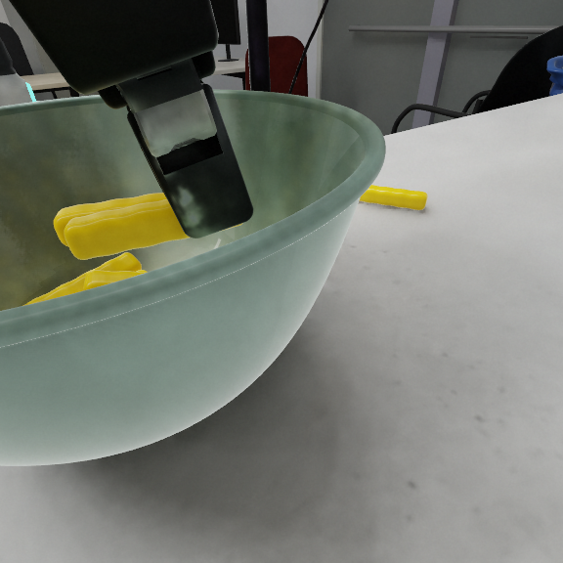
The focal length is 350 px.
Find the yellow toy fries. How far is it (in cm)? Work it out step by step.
Location: (151, 225)
Edge pixels: (120, 209), (129, 250)
Apparent span = sqrt((129 - 120)**2 + (250 - 209)**2) = 42 px
Physical span ~ 1.2 cm
Distance from the camera = focal length * physical span / apparent span = 350 * 1.2 / 42 = 10.0 cm
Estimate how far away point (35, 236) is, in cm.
15.9
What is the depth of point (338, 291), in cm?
18.0
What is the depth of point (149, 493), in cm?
10.6
